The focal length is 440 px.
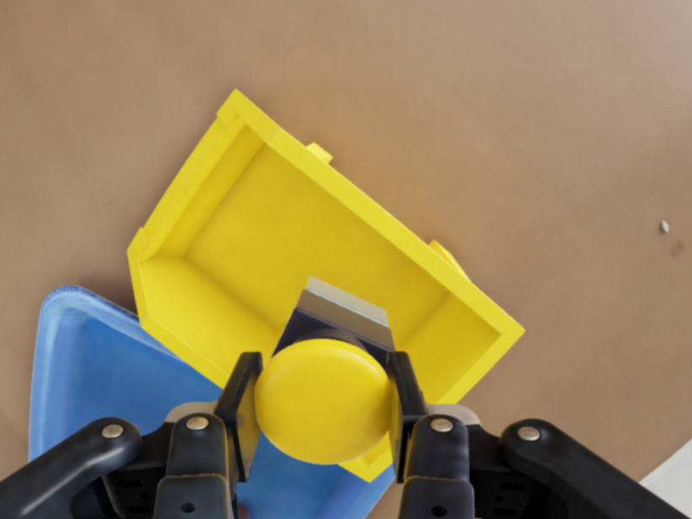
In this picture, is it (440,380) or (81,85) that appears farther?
(81,85)

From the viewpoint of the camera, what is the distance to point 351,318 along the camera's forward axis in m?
0.152

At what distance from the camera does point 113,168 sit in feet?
0.801

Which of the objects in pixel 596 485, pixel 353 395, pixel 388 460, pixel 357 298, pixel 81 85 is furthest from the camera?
pixel 81 85

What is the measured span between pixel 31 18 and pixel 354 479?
402mm

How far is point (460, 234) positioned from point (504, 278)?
0.041 meters

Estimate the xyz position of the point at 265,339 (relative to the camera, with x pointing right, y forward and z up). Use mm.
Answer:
(-46, 244, -46)

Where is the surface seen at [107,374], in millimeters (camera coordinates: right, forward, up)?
(-171, 275, -83)

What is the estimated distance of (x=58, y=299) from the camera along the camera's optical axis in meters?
0.238

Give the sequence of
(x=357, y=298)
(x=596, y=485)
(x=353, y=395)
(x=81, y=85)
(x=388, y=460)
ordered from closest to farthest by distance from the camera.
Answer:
(x=596, y=485)
(x=353, y=395)
(x=357, y=298)
(x=388, y=460)
(x=81, y=85)

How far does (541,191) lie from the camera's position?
24.8 cm

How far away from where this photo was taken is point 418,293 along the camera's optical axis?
259 mm

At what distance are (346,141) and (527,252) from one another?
0.426 ft

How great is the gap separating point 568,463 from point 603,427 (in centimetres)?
29.1

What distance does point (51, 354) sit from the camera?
251 mm

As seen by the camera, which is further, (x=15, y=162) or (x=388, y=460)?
(x=15, y=162)

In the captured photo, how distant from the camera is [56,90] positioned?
23.1cm

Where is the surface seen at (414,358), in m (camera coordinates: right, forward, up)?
(0.039, 0.243, -0.056)

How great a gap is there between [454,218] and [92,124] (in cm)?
23.4

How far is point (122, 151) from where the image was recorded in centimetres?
24.2

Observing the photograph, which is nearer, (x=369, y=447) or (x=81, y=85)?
(x=369, y=447)

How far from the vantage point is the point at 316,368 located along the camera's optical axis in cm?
11.1

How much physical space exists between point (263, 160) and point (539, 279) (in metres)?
0.185
